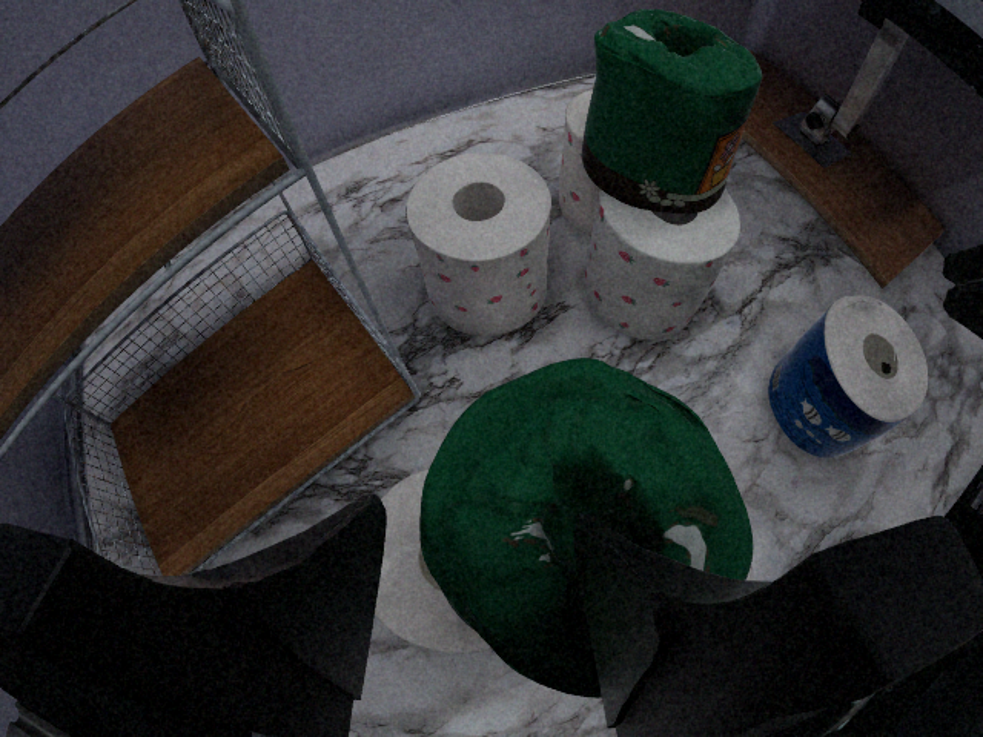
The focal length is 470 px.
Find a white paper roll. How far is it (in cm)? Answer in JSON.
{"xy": [487, 258], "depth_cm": 30.9}
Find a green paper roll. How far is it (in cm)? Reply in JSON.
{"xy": [644, 126], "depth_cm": 25.9}
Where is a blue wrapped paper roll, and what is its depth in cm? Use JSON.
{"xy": [834, 404], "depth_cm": 28.4}
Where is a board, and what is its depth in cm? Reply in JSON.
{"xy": [797, 120], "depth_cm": 51.2}
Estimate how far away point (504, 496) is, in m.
0.139
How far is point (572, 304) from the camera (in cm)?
42.2
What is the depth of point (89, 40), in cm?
25.7
